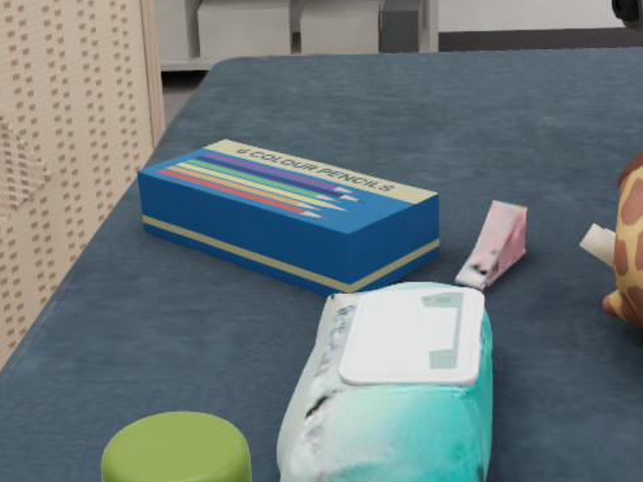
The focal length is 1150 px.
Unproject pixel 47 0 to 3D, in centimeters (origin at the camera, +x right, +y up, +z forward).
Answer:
(-38.2, 33.5, 157.8)

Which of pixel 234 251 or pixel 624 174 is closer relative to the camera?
pixel 624 174

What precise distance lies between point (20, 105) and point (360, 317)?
1.07 metres

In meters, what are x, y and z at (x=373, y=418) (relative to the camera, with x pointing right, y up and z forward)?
(0.024, -0.084, 0.551)

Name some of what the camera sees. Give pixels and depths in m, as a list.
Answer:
- wet wipes pack [374, 467]: 0.536 m
- pink block [503, 226]: 0.811 m
- blue box [300, 243]: 0.780 m

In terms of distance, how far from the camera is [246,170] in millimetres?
868

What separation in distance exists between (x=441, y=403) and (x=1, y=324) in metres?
1.18

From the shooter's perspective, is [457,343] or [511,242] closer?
[457,343]

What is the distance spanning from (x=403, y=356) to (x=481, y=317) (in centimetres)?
6.3

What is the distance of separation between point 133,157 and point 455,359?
4.262ft

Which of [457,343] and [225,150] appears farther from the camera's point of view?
[225,150]

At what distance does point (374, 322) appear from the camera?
614 millimetres

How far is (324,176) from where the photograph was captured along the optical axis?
0.85 meters

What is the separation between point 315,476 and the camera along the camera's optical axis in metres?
0.54

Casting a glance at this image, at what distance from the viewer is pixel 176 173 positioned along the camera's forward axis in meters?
0.87

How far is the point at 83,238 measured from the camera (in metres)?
1.74

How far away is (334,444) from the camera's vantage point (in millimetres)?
545

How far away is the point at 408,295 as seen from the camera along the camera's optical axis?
2.109 feet
